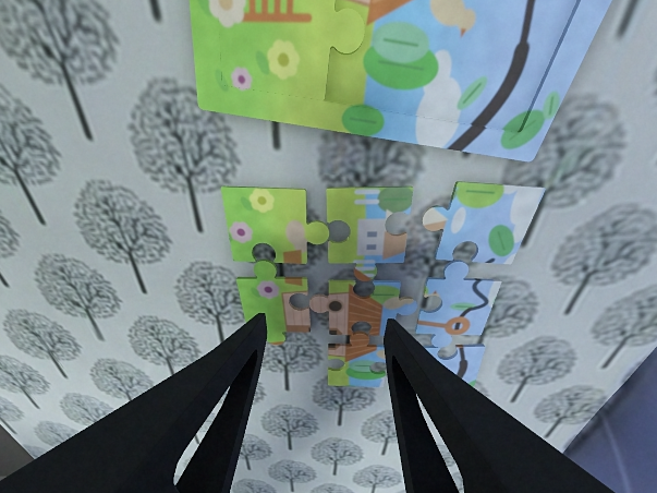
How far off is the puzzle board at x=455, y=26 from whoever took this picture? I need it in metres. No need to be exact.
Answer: approximately 0.09 metres
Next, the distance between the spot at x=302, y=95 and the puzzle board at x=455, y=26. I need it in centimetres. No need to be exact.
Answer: approximately 6 centimetres
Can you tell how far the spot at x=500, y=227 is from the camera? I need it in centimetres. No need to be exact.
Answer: approximately 12 centimetres
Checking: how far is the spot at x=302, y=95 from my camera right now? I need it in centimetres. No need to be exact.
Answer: approximately 10 centimetres
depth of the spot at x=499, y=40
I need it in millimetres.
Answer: approximately 92 millimetres
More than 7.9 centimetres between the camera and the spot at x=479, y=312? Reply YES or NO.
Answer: YES
